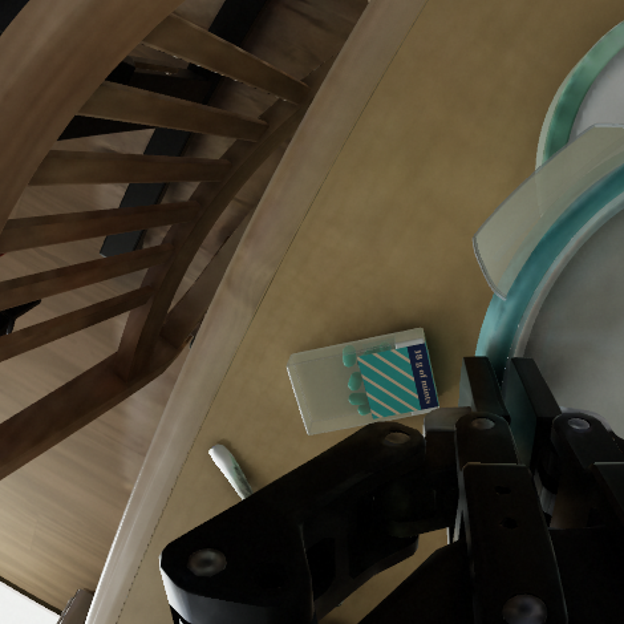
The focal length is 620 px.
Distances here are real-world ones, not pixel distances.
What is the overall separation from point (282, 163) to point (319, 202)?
28 mm

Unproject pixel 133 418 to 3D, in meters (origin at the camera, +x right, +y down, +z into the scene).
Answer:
(-0.384, 0.222, 1.271)

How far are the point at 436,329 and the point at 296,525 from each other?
0.236m

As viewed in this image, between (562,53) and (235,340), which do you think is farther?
(235,340)

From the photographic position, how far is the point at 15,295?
349mm

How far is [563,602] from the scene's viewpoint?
2.63 inches

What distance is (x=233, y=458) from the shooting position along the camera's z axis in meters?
0.354

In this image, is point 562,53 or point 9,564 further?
point 9,564

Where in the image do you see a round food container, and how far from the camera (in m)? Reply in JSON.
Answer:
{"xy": [586, 75], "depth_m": 0.202}

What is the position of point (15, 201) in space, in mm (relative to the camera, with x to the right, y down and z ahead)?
(-147, -55, 279)

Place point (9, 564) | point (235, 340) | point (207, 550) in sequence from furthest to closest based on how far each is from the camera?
point (9, 564) > point (235, 340) > point (207, 550)

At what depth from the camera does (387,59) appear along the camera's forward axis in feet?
0.909

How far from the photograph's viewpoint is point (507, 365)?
0.160 m

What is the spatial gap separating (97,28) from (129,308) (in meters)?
0.339

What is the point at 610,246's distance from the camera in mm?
156

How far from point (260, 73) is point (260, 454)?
0.241 meters

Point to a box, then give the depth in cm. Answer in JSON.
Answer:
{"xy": [336, 389], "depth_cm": 31.6}

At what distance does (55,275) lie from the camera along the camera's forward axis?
0.383m

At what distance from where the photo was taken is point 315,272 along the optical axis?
12.41 inches
